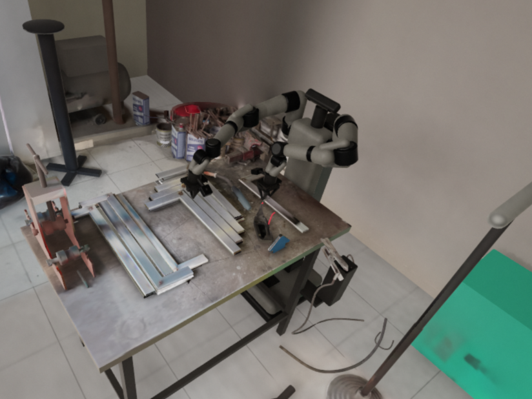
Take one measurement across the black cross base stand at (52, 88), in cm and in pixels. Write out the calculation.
Physical size ≈ 118.3 cm
Opposite edges: (35, 19), (75, 175)
Size in the image = √((75 - 35)² + (175 - 19)²) = 161 px
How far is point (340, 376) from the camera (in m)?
2.18
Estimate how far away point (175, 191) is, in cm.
174.7
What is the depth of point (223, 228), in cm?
160.0
